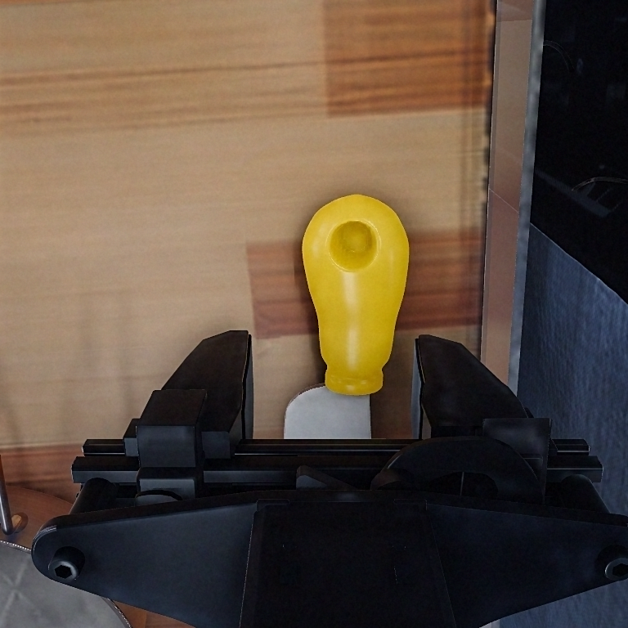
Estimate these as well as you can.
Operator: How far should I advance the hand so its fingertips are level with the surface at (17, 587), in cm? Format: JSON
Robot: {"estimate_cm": 1.9}
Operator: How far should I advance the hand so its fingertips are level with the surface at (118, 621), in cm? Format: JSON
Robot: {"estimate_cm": 1.9}
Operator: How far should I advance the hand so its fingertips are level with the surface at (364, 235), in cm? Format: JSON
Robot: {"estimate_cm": 0.8}
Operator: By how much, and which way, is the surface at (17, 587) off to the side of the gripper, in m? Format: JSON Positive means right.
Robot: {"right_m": -0.105}
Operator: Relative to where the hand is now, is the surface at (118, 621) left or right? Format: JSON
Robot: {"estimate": "left"}
